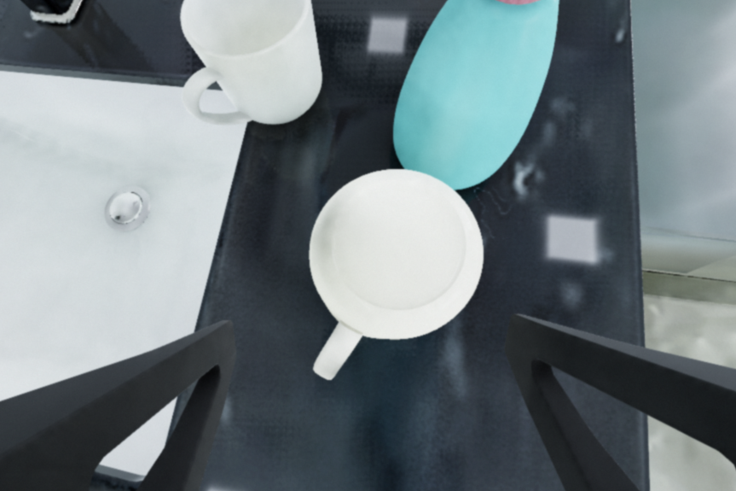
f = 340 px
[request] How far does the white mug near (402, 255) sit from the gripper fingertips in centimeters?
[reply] About 4.4 centimeters
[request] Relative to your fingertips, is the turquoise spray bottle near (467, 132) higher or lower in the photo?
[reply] Higher
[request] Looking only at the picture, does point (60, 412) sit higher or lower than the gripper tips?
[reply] Lower
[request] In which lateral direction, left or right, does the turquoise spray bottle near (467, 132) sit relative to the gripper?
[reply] Right
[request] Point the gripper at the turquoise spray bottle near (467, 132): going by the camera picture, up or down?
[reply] Up
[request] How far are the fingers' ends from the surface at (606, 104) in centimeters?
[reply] About 27.0 centimeters
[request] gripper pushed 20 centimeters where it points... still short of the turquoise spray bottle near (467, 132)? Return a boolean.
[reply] False
